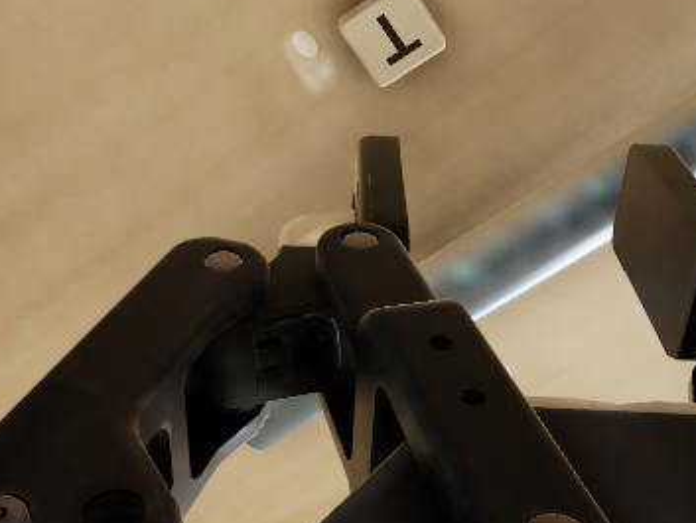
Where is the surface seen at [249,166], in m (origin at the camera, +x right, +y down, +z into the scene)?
(-0.025, -0.024, 0.230)

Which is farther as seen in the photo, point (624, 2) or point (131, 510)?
point (624, 2)

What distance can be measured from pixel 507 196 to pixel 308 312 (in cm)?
12.4

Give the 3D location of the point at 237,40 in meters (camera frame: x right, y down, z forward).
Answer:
(-0.026, -0.052, 0.213)

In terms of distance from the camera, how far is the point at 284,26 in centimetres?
21.1

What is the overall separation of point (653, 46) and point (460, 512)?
162mm

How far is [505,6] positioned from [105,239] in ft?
0.393

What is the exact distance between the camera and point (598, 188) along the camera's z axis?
20.5 cm

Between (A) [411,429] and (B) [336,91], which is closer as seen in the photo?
(A) [411,429]

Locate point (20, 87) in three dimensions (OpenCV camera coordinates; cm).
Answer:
(-8.1, -4.3, 22.1)

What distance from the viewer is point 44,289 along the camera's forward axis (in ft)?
0.826

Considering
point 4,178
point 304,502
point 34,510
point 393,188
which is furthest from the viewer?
point 304,502

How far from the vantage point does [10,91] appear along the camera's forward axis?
0.221m

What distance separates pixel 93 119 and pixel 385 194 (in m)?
0.112

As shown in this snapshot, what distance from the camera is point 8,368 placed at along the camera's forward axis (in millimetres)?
267

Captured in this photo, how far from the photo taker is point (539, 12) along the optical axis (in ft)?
0.683

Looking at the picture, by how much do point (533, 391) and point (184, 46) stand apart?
0.138m

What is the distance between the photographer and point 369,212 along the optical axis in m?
0.136

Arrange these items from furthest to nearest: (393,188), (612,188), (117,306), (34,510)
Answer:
1. (612,188)
2. (393,188)
3. (117,306)
4. (34,510)

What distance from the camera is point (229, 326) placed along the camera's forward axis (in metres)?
0.113

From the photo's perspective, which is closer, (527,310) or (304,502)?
(527,310)

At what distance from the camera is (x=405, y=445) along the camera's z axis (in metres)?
0.096
